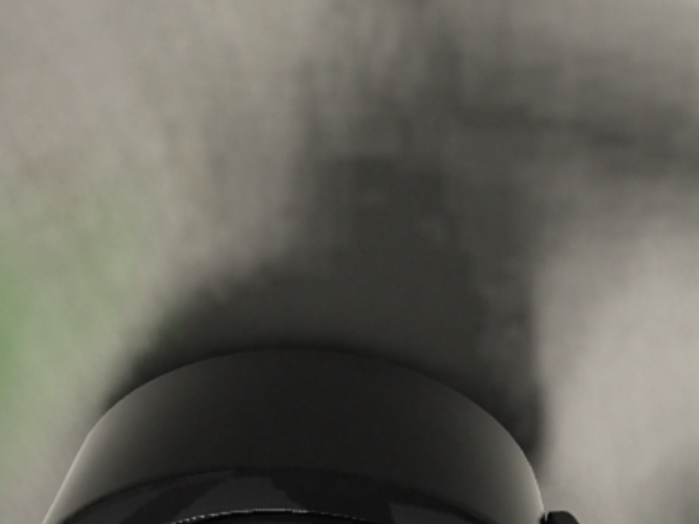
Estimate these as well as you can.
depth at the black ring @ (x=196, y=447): 8 cm
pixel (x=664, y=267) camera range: 8 cm
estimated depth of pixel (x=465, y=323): 9 cm
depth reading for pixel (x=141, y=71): 7 cm
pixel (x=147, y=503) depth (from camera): 7 cm
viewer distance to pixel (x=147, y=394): 9 cm
